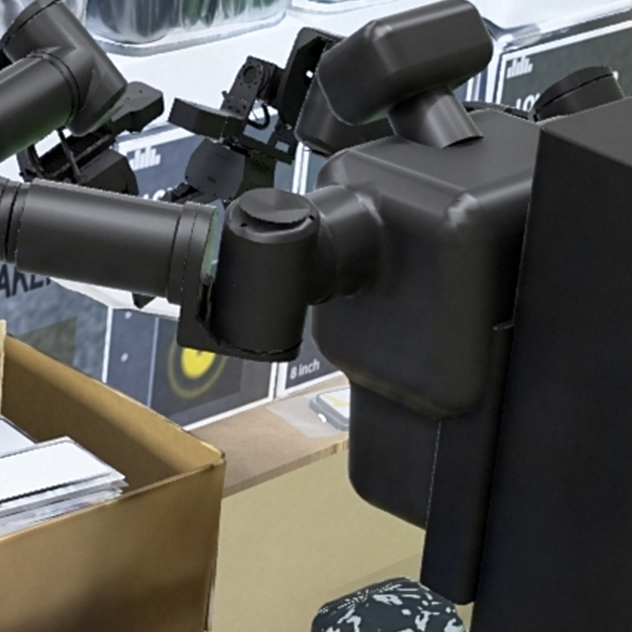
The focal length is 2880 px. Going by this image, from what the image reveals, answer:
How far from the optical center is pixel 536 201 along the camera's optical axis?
253.3 centimetres

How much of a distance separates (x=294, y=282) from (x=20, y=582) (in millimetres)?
447

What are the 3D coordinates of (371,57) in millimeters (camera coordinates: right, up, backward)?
(51, 237, -2644)

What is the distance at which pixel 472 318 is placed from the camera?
8.427 feet

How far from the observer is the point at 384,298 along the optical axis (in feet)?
8.58

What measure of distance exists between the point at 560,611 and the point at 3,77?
2.367ft

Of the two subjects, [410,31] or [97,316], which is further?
[97,316]

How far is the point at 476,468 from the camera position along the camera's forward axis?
2.64 metres

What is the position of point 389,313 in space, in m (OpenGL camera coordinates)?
(0.067, 0.002, -2.615)

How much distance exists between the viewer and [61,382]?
10.162 feet

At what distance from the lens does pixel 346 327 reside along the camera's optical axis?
2.66 meters

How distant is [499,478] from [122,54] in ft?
2.79

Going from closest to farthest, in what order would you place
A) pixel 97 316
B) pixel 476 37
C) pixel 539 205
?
1. pixel 539 205
2. pixel 476 37
3. pixel 97 316

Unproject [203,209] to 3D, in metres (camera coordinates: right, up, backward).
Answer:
(-0.099, 0.094, -2.546)

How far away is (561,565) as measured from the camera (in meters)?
2.62

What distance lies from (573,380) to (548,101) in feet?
1.30

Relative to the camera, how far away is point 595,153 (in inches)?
97.35

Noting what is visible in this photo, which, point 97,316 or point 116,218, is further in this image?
point 97,316

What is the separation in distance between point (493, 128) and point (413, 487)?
34.6 centimetres

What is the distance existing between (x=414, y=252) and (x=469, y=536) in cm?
28.2

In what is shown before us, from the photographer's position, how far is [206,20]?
130.07 inches

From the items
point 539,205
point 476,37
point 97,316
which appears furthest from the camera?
point 97,316

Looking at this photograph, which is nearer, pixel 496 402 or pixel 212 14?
pixel 496 402
